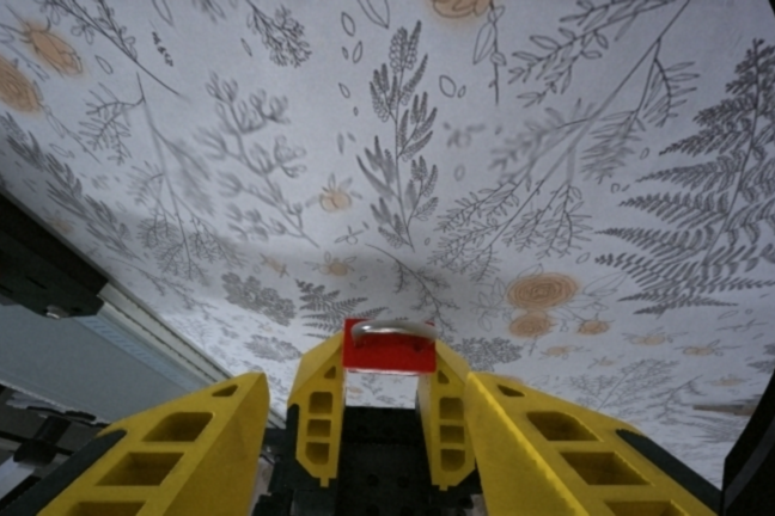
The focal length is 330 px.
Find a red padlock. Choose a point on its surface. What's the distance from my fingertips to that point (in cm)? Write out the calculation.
Where the fingertips would meet: at (366, 385), depth ≈ 9.9 cm
Red padlock: at (368, 356), depth ≈ 13.4 cm
Ahead = object depth − fingertip depth = 13.4 − 9.9 = 3.5 cm
Right of the fingertips ≈ 0.2 cm
Down from the fingertips ≈ 0.2 cm
Total distance = √(ahead² + right² + down²) = √(3.5² + 0.2² + 0.2²) = 3.5 cm
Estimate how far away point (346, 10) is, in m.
0.112
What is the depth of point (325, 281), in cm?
23.1
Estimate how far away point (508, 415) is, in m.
0.074
